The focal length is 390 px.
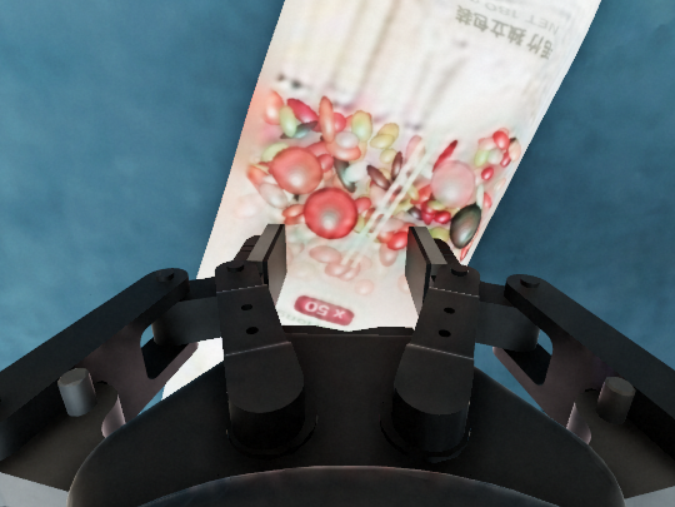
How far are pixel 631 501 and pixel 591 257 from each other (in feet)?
0.48

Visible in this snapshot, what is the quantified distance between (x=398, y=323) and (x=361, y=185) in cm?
6.4

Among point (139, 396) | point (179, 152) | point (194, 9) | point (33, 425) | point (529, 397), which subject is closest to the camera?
point (33, 425)

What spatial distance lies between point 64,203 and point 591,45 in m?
0.23

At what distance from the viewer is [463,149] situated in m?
0.14

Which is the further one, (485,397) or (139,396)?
(139,396)

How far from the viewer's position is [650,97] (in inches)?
6.09

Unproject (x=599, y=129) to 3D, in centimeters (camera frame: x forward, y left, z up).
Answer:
(16.0, -11.1, 5.2)

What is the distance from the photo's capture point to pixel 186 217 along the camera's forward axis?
178 millimetres

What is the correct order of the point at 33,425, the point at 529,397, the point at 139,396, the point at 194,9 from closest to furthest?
the point at 33,425 → the point at 139,396 → the point at 194,9 → the point at 529,397

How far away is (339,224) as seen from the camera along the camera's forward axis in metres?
0.15

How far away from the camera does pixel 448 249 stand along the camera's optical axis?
0.466ft

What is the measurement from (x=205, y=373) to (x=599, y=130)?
0.578 ft

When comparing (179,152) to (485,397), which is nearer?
(485,397)

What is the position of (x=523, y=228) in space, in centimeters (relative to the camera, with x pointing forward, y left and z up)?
(17.8, -8.6, 1.2)

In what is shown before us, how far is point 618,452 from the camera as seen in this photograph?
0.07 meters

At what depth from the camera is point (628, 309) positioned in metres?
0.19

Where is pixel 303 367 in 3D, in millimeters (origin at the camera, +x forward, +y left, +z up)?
(79, 7, -22)

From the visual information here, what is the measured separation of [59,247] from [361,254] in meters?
0.14

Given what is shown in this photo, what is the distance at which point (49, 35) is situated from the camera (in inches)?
5.88

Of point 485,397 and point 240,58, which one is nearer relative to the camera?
point 485,397

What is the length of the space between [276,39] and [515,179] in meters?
0.12

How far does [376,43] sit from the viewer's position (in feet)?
0.42
